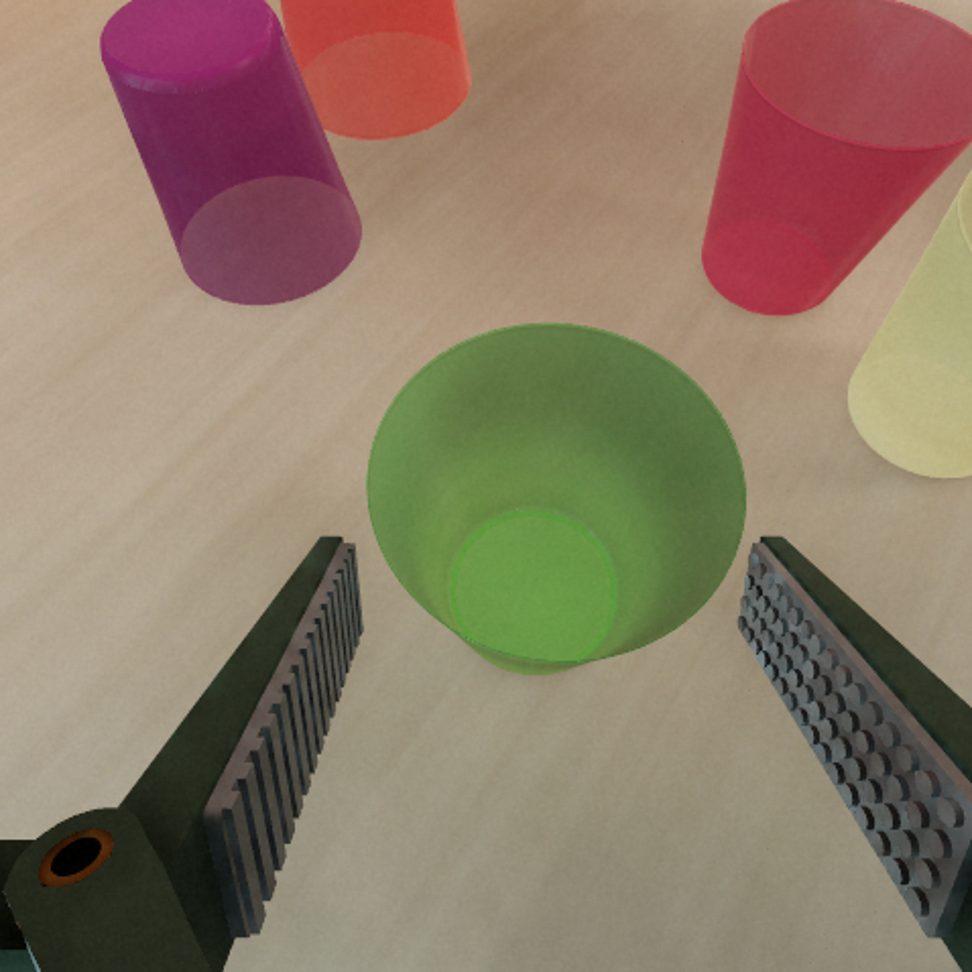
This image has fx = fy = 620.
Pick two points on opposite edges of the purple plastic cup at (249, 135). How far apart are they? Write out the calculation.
True span ≈ 6.2 cm
Opposite edges: (148, 175), (315, 110)
Span in the image = sqrt((315 - 148)^2 + (175 - 110)^2) = 179 px
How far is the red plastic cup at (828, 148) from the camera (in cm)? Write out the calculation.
True span ≈ 7.2 cm
Opposite edges: (738, 64), (902, 217)
Span in the image = sqrt((902 - 738)^2 + (217 - 64)^2) = 224 px
Depth = focal length * true span / span in the image = 620 * 7.2 / 224 = 19.9 cm
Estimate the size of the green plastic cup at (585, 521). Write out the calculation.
True span ≈ 8.0 cm
Opposite edges: (427, 363), (685, 621)
Span in the image = sqrt((685 - 427)^2 + (621 - 363)^2) = 365 px
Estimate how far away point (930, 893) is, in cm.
7.8
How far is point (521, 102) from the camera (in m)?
0.312
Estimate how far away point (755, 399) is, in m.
0.235
